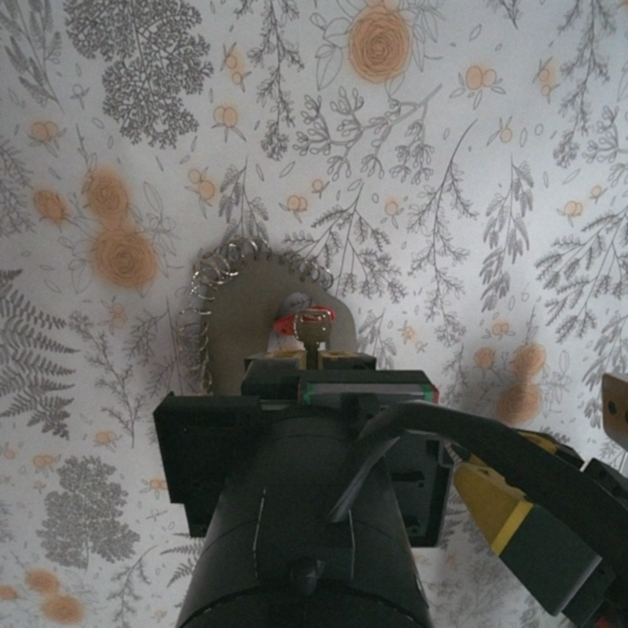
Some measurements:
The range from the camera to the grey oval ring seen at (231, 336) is 218 millimeters.
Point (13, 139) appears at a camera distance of 184 millimeters.
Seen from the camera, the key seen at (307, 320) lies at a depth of 202 millimeters.
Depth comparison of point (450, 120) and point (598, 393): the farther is point (598, 393).
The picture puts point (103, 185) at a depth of 193 millimeters.
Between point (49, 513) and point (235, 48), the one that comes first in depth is point (235, 48).
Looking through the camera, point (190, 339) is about 223 millimeters away.
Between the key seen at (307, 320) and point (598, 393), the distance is 268 millimeters.
